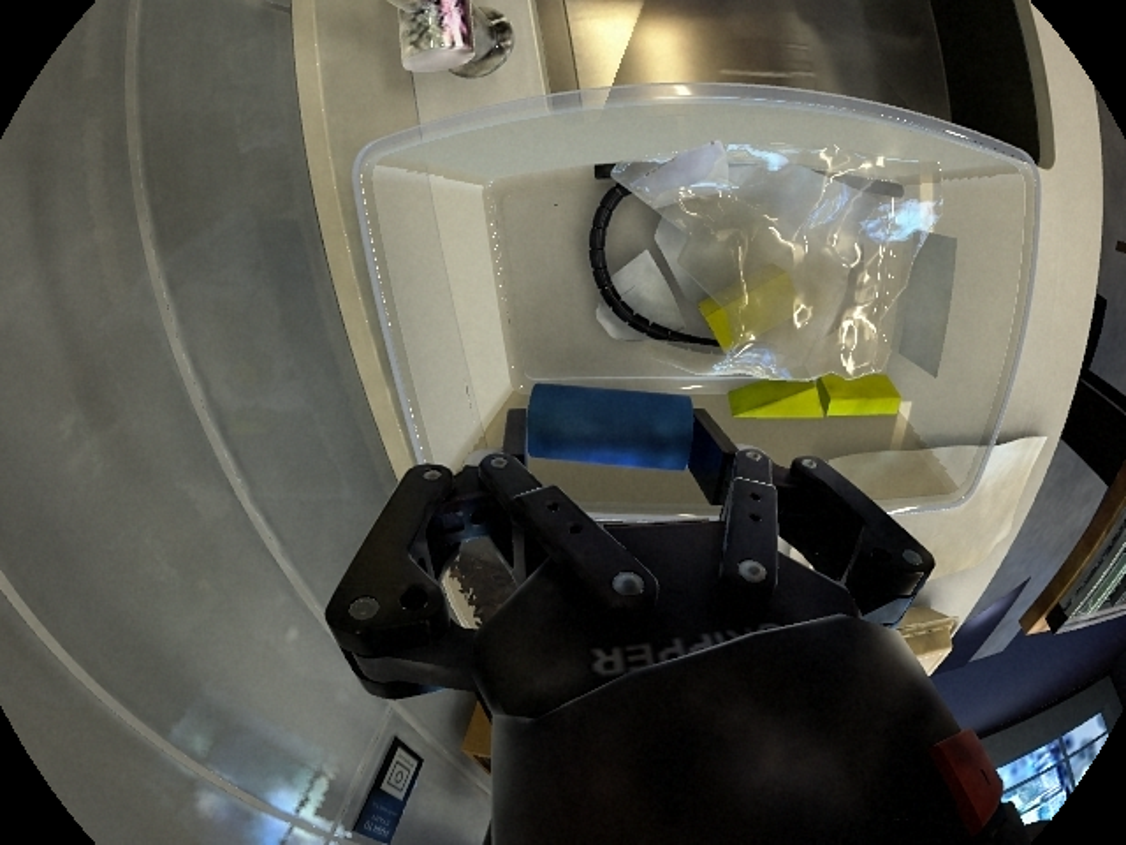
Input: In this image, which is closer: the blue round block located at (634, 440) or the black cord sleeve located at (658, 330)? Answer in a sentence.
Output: Of the blue round block located at (634, 440) and the black cord sleeve located at (658, 330), the shallower in depth is the blue round block.
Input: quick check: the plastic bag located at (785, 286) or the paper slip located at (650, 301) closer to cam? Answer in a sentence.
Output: Between the plastic bag located at (785, 286) and the paper slip located at (650, 301), the one that comes first in depth is the plastic bag.
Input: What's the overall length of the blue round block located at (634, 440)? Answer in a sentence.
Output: The true length of the blue round block located at (634, 440), not its pixel size, is 5.8 centimetres.
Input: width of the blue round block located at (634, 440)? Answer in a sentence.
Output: The blue round block located at (634, 440) has a width of 2.7 centimetres.
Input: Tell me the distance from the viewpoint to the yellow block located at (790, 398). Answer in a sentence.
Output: In this image, the depth of the yellow block located at (790, 398) is roughly 24.9 centimetres.
